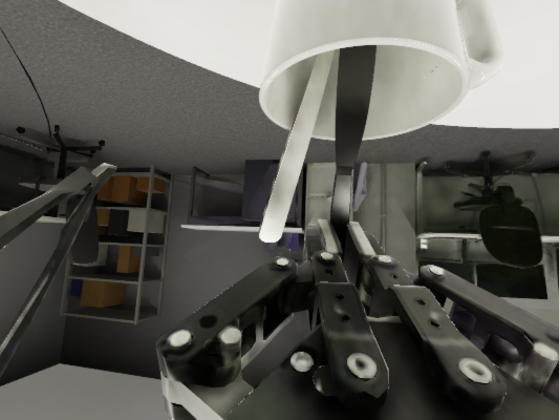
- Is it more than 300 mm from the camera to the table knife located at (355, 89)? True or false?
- False.
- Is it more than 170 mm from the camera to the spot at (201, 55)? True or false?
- True.
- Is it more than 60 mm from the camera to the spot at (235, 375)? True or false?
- True.
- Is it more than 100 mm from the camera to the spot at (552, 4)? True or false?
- True.
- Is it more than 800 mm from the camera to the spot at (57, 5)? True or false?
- True.
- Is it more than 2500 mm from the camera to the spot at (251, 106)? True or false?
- False.
